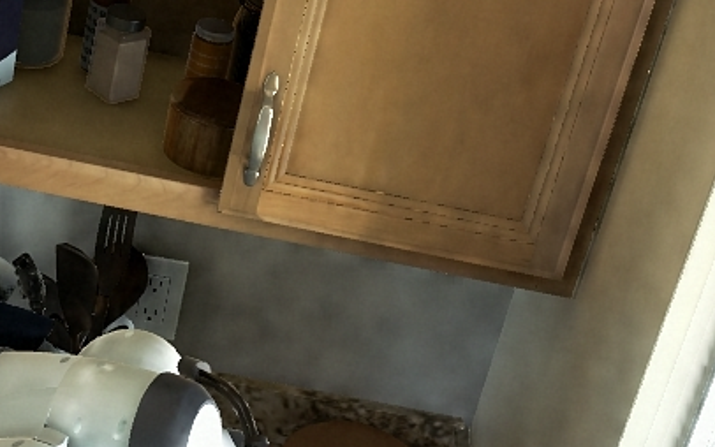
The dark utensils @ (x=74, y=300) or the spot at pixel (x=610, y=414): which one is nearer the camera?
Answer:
The spot at pixel (x=610, y=414)
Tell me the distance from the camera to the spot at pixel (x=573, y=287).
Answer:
6.7 ft
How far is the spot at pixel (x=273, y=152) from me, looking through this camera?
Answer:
6.3 ft
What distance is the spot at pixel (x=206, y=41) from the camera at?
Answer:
6.7 ft
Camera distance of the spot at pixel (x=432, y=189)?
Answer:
6.4 ft
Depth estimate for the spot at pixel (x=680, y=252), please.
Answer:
5.5 ft
